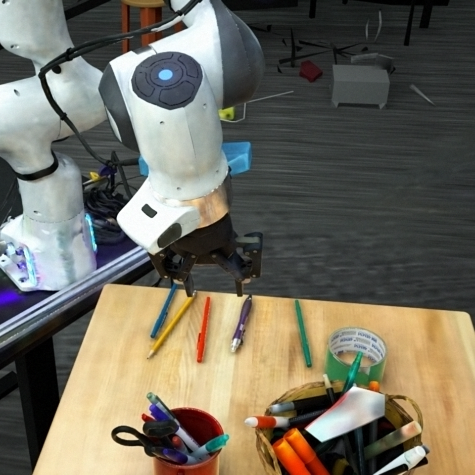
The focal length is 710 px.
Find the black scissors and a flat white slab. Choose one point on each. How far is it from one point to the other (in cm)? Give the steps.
Black scissors: at (160, 430), depth ~ 77.7 cm
Flat white slab: at (333, 422), depth ~ 78.4 cm
Difference across the image ~ 19.1 cm
Depth difference = 78.4 - 77.7 = 0.7 cm
Straight-line distance = sqrt(difference across the image**2 + depth difference**2) = sqrt(19.1**2 + 0.7**2) = 19.1 cm
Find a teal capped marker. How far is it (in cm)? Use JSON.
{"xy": [222, 441], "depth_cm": 78.3}
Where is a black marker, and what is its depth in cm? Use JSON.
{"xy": [320, 399], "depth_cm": 83.2}
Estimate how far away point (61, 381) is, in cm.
242.0
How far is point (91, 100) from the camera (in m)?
1.178
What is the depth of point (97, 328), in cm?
112.7
